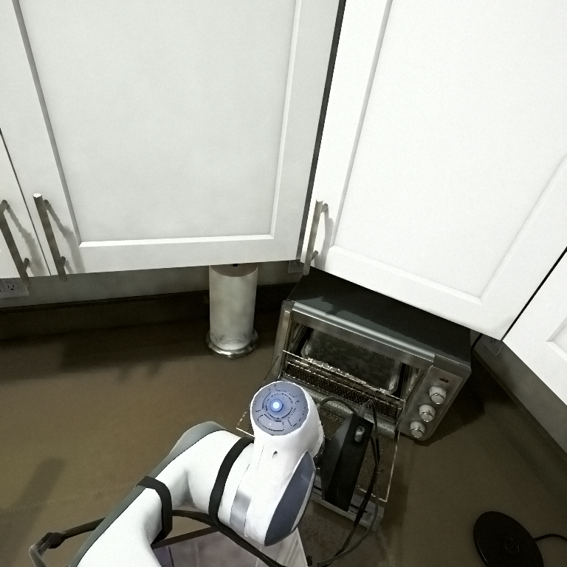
what depth is the spot at pixel (42,526) at
Answer in a sentence.
The spot at pixel (42,526) appears at a camera distance of 27.7 in.
Between the paper towel holder at (250,346) and the spot at pixel (128,38), which is at greater depth? Answer in a sentence.
Measured from the camera, the farther of the paper towel holder at (250,346) and the spot at pixel (128,38) is the paper towel holder at (250,346).
Which is nearer in depth, the spot at pixel (97,47) or the paper towel roll at (233,286)? Answer in a sentence.
Of the spot at pixel (97,47) and the paper towel roll at (233,286), the camera is closer to the spot at pixel (97,47).
What's the camera's distance to the spot at pixel (14,476)? Answer in a sentence.
In camera coordinates, the spot at pixel (14,476) has a depth of 30.2 in.
